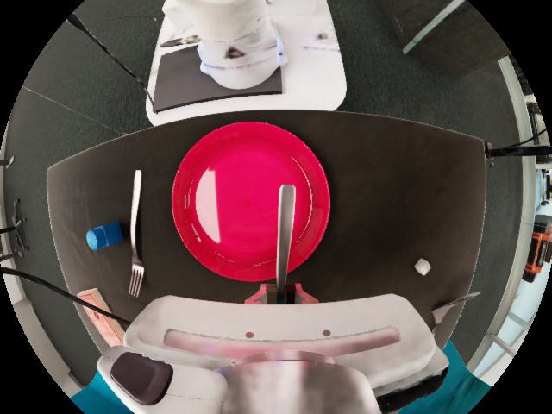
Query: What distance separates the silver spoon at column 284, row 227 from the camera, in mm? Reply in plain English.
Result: The z-distance from the camera to the silver spoon at column 284, row 227 is 170 millimetres.
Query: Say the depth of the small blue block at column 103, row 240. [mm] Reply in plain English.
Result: Seen from the camera, the small blue block at column 103, row 240 lies at a depth of 195 millimetres.
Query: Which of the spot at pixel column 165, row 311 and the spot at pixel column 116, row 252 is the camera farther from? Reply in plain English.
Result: In terms of distance to the camera, between the spot at pixel column 165, row 311 and the spot at pixel column 116, row 252 the larger belongs to the spot at pixel column 116, row 252.
